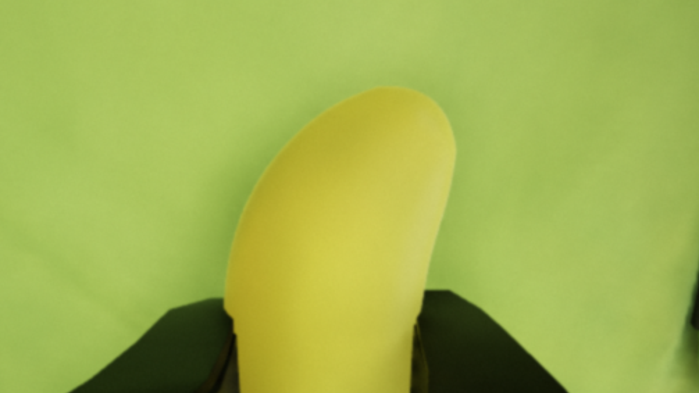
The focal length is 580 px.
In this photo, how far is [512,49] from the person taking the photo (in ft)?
0.381

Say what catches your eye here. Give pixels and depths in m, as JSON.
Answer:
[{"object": "yellow banana", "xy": [366, 278], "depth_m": 0.078}]

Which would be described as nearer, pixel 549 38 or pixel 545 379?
pixel 545 379

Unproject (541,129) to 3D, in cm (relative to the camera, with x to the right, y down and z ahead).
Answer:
(3.9, -1.4, 12.1)

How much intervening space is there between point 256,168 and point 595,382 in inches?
3.78

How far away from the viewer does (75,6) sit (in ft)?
0.362

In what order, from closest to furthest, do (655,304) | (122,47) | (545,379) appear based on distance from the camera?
1. (545,379)
2. (122,47)
3. (655,304)

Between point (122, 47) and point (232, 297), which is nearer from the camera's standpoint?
point (232, 297)

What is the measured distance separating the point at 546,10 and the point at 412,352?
0.071 m

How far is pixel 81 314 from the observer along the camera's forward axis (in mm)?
130

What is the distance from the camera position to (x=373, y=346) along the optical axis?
0.081m

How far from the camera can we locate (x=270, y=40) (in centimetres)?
11.4

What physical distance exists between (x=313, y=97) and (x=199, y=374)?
6.4cm

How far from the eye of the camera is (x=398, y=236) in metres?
0.078

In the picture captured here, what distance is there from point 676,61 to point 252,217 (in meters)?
0.091

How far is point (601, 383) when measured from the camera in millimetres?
140

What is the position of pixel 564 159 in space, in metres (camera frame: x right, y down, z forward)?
(0.045, -0.008, 0.123)

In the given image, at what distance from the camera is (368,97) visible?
81 mm
